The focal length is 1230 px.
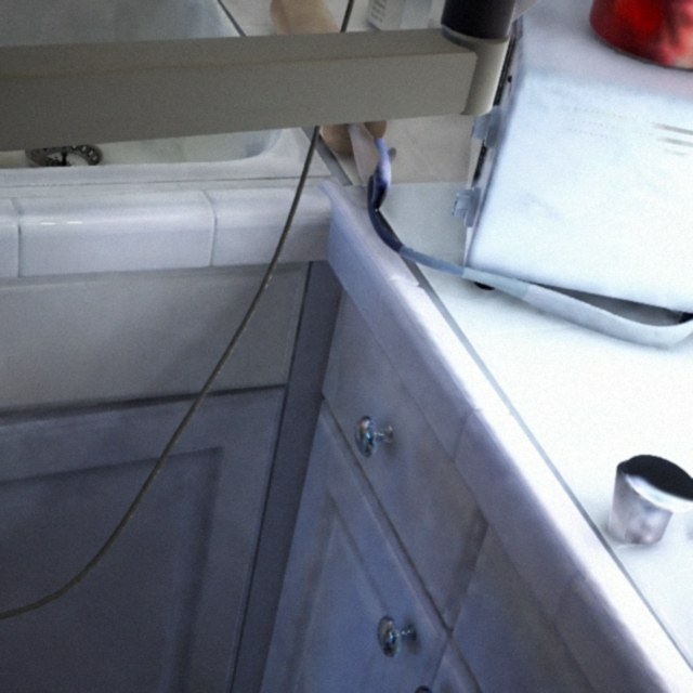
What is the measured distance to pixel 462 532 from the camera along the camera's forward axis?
0.919 m

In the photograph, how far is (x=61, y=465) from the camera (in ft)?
3.655

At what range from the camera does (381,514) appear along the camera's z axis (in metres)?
1.073

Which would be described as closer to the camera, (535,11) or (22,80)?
(22,80)

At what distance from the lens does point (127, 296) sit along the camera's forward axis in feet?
3.405

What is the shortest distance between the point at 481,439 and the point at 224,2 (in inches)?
28.69

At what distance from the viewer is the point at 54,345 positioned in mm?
1043

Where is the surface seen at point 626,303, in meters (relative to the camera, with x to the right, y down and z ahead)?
(0.230, -0.035, 1.014)

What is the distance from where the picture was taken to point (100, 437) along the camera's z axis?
1113 millimetres

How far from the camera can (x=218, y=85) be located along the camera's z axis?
1.262ft

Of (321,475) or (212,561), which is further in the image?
(212,561)

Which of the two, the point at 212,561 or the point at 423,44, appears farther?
the point at 212,561

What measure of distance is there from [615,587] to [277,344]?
18.67 inches

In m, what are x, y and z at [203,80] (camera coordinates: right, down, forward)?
(-0.044, -0.082, 0.381)

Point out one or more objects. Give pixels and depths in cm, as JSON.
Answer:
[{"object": "small silvery cylinder", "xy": [649, 508], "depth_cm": 77.0}]

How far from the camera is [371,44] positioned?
16.32 inches

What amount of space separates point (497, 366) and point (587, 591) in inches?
8.72

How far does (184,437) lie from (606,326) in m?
0.417
